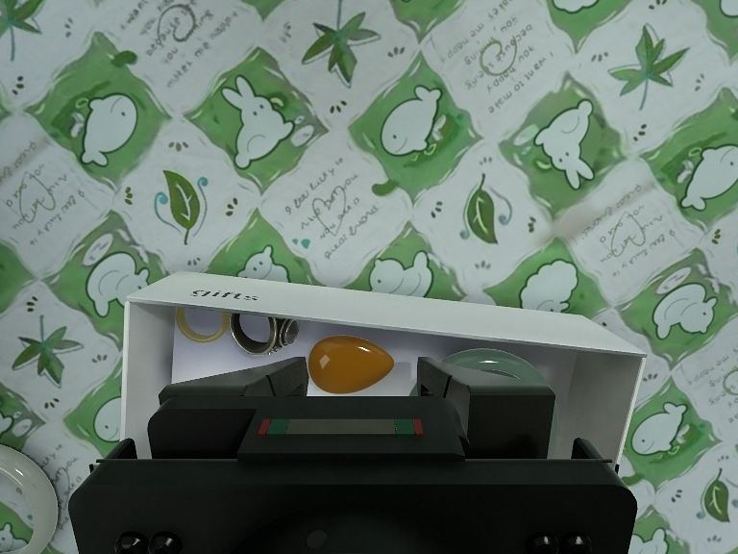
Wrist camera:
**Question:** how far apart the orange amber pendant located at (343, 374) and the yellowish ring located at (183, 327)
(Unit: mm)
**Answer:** 73 mm.

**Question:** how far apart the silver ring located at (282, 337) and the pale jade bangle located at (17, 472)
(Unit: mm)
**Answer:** 143 mm.

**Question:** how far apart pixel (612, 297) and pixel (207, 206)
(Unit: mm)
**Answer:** 194 mm.

